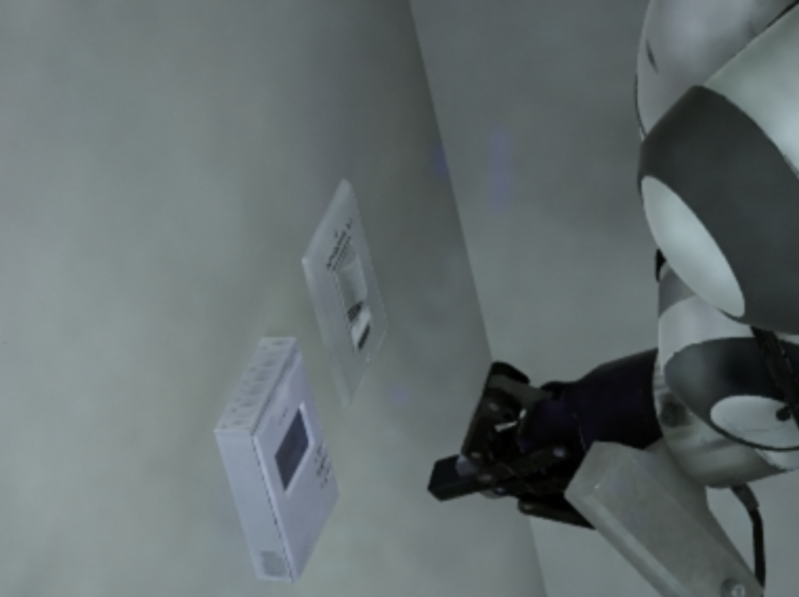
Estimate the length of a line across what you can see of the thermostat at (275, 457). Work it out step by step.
True span ~ 12.6 cm
Opposite edges: (249, 360), (305, 567)
Span in pixels = sqrt((305 - 249)**2 + (567 - 360)**2) = 214 px
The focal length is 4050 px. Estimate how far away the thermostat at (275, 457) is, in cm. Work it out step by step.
Distance = focal length * true span / span in pixels = 4050 * 12.6 / 214 = 238.5 cm
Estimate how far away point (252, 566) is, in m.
2.327
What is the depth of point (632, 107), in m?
2.491
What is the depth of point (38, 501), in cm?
206.5
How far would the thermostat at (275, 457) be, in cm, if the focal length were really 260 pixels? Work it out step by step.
Distance = focal length * true span / span in pixels = 260 * 12.6 / 214 = 15.3 cm
